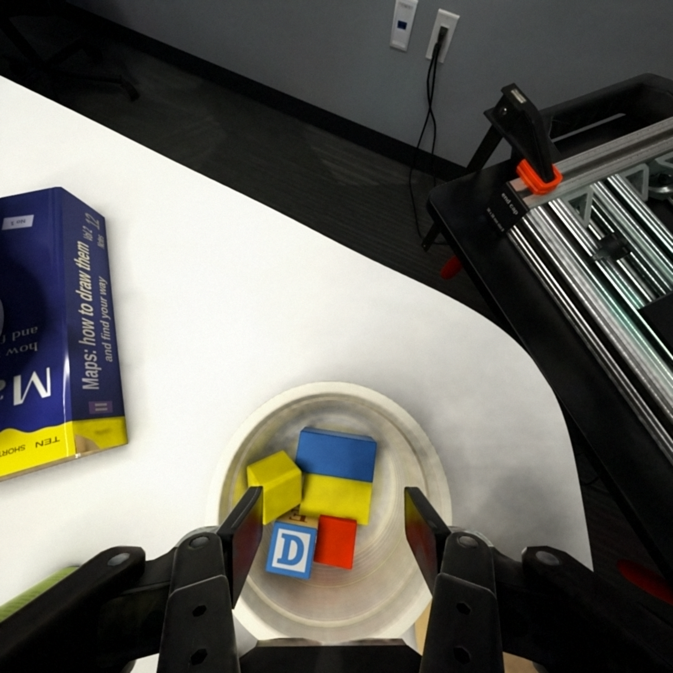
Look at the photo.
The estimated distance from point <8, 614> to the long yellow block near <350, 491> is 0.216 m.
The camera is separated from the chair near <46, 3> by 1.004 m.
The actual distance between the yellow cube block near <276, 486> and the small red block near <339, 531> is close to 0.058 m.
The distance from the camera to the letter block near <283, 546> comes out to 0.165 m.
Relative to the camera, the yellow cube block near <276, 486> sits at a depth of 0.164 m.
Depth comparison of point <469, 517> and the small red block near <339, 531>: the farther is point <469, 517>.
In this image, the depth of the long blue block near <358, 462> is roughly 0.189 m.
